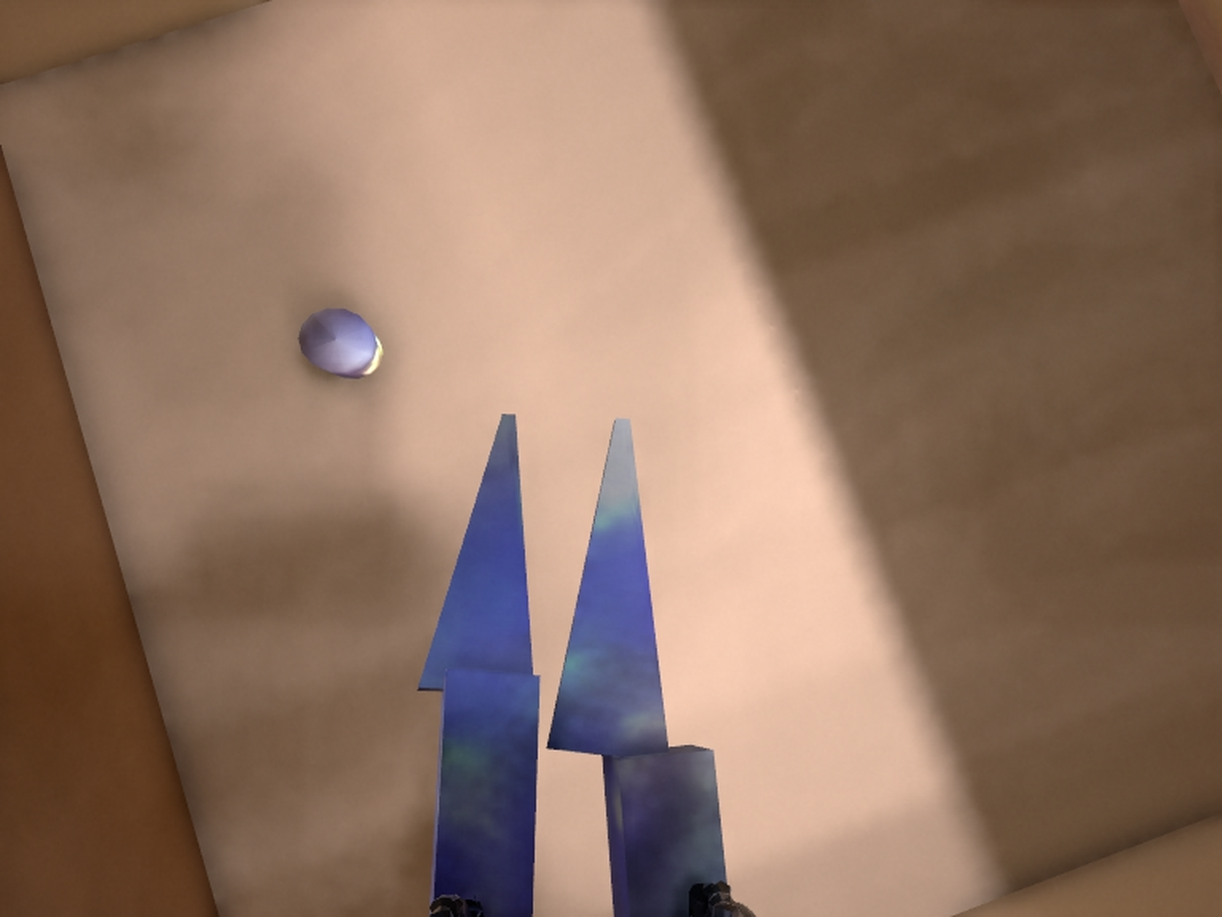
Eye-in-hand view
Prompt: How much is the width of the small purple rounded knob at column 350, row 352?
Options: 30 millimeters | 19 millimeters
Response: 19 millimeters

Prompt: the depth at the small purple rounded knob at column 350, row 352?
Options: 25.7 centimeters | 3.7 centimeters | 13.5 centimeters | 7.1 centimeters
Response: 25.7 centimeters

